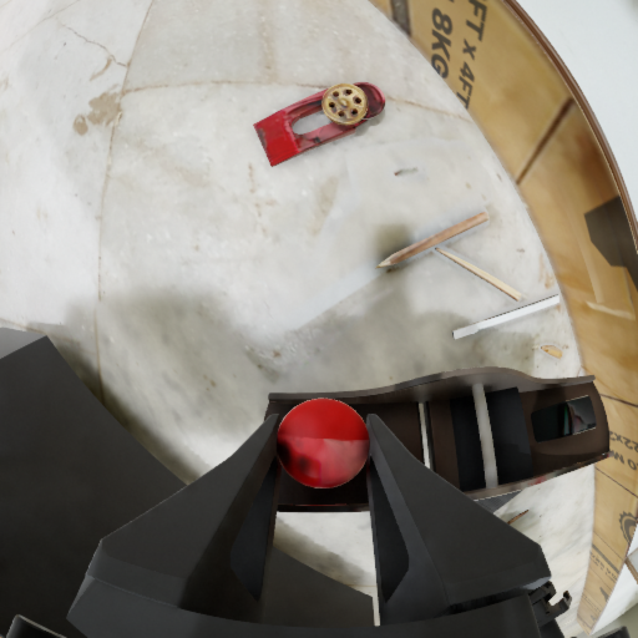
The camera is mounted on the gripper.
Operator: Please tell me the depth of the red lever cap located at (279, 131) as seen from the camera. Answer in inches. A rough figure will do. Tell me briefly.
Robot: Maybe 8 inches.
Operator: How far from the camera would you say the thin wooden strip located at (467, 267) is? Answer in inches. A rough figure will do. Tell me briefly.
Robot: Depth: 9 inches.
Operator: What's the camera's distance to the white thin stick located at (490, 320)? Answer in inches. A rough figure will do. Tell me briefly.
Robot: Roughly 9 inches.
